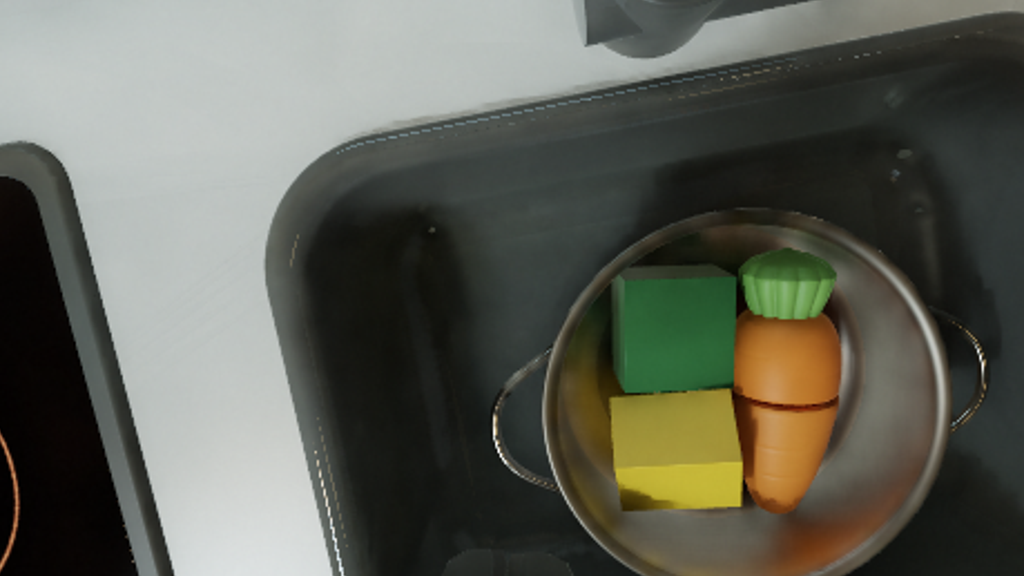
In camera coordinates, the green block @ x=699, y=324 has a depth of 22 centimeters.
The real width of the green block @ x=699, y=324 is roughly 4 centimeters.
The range from the camera to the yellow block @ x=652, y=443 is 22 centimeters.
To fit around the yellow block @ x=652, y=443, the fingers should spread 4 centimeters.
